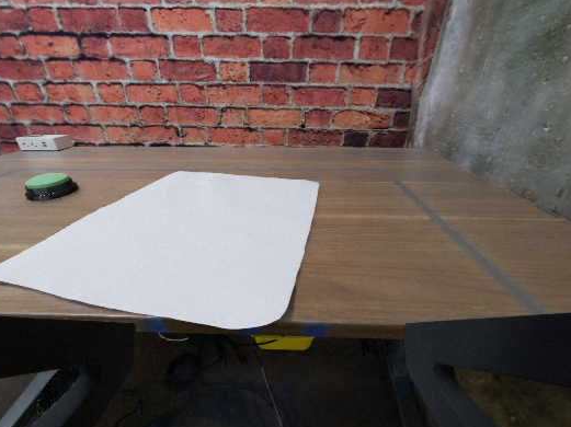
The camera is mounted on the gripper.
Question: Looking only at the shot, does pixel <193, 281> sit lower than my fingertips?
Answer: no

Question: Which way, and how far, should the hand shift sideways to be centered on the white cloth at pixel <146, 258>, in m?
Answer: left: 0.181 meters

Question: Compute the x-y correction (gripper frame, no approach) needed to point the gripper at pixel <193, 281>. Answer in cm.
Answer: left: 10.5 centimeters, then down: 2.3 centimeters

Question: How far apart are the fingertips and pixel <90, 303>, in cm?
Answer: ~27.8 centimeters

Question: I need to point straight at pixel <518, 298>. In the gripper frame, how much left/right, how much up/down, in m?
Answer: right: 0.272 meters, then down: 0.037 meters

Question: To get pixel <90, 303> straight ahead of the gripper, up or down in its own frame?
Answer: down

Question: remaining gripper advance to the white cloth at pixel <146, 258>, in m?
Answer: ~0.248 meters

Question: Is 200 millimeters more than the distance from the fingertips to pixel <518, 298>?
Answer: no

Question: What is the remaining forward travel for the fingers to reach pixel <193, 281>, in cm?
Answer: ~21.6 centimeters

